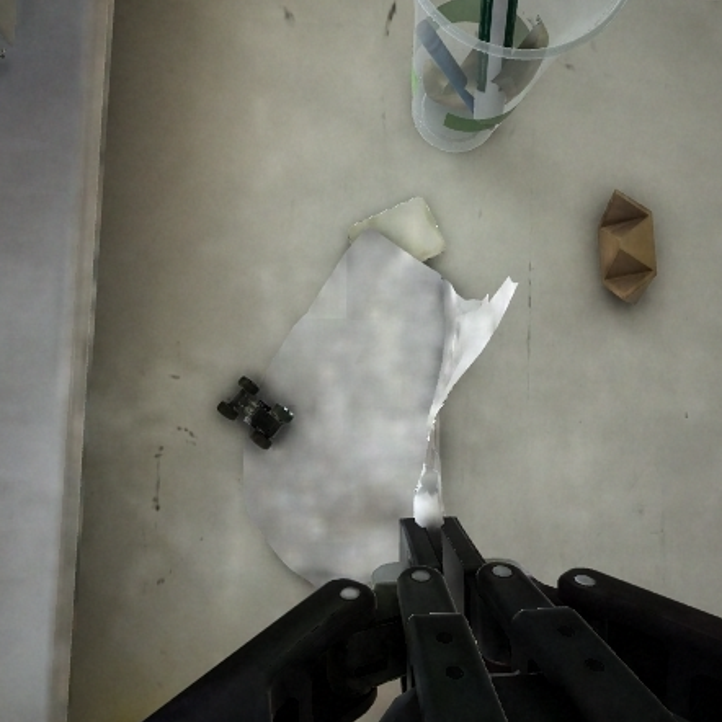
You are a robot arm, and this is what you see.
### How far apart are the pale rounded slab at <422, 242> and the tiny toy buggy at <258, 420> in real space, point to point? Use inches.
5.6 in

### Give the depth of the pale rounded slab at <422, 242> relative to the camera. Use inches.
11.2 in

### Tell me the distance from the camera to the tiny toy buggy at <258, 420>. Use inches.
10.2 in

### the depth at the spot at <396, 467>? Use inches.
10.6 in

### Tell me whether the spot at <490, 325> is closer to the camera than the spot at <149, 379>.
yes

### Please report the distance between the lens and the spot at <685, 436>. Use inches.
11.1 in

